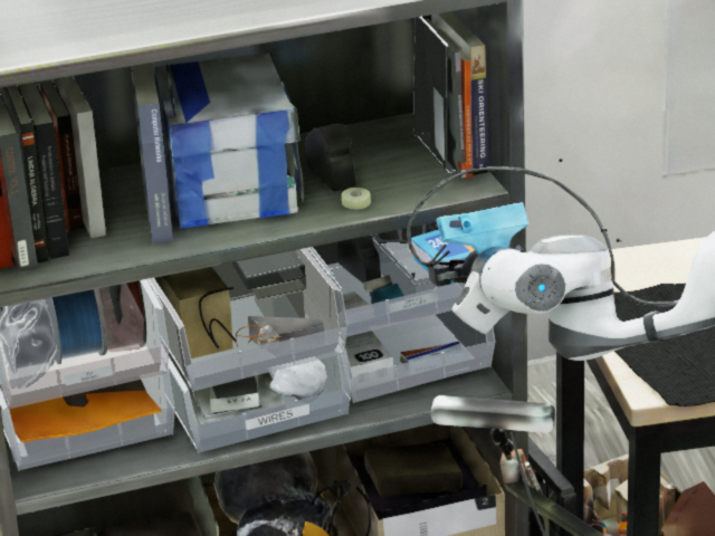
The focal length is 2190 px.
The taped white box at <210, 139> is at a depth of 3.5 metres.
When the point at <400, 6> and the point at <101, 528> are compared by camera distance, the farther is the point at <101, 528>.
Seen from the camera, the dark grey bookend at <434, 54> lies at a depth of 3.6 metres.
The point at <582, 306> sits 3.1 metres from the camera.
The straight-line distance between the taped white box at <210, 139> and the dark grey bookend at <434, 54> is 0.4 metres.
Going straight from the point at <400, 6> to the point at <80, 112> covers 0.5 metres.
